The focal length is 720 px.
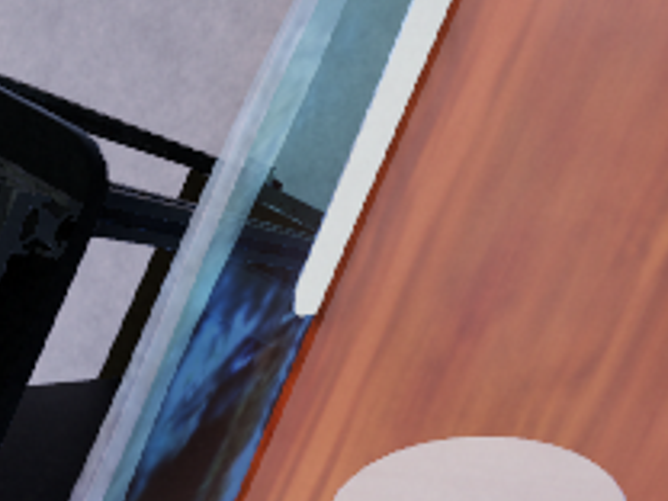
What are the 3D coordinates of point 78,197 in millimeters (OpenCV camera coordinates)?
(-80, -16, 250)

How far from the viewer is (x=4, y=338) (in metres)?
0.26

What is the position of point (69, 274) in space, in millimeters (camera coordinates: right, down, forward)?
(-85, 9, 257)

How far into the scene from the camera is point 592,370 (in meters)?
0.14

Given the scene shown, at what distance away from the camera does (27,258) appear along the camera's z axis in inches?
10.12

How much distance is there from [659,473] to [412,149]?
0.09 m

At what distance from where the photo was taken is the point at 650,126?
141mm

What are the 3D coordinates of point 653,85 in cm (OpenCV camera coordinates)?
(6.6, -3.4, 14.1)

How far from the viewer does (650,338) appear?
0.447 feet

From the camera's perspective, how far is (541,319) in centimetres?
14.6

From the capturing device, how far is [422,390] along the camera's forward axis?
0.511 ft

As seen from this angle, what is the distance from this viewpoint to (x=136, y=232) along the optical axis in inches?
12.55

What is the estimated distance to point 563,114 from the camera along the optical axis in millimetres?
149
